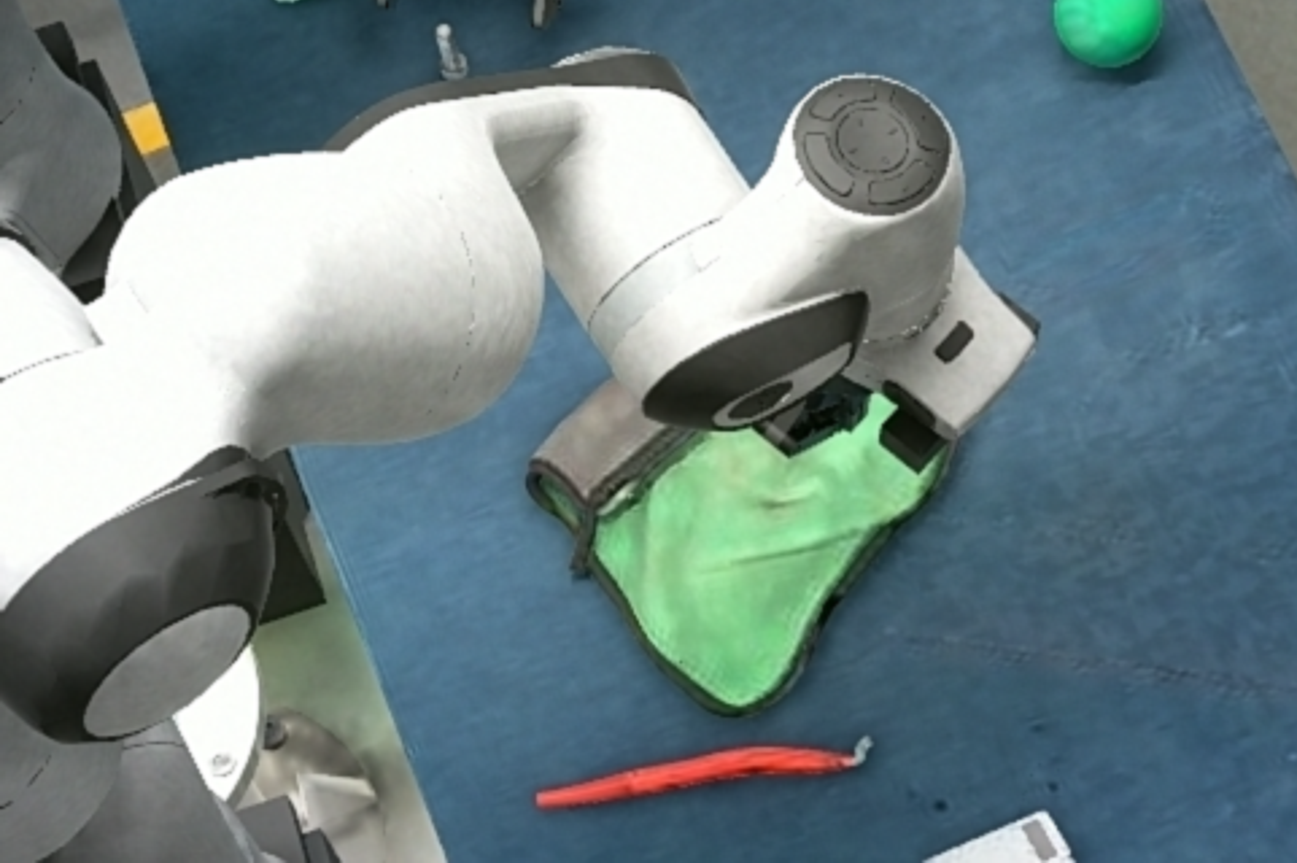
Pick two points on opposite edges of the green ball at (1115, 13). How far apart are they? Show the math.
Physical size: about 6.2 cm
Edge pixels: (1054, 13), (1162, 13)
Size in pixels = 1162 - 1054 = 108 px
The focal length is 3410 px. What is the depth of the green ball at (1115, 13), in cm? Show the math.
Distance from the camera = focal length * physical size / size in pixels = 3410 * 6.2 / 108 = 195.8 cm
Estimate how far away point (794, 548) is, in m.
1.889
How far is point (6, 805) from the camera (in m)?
1.289
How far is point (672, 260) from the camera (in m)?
1.478
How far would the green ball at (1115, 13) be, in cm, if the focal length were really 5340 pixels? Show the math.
Distance from the camera = focal length * physical size / size in pixels = 5340 * 6.2 / 108 = 306.6 cm
